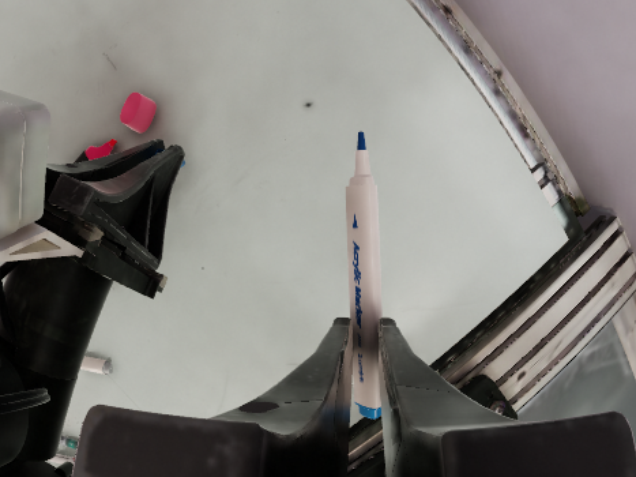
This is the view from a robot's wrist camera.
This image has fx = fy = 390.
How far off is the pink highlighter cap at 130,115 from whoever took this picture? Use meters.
0.262
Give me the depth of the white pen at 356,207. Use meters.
0.140
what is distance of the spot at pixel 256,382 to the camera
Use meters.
0.315
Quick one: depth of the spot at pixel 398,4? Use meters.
0.296
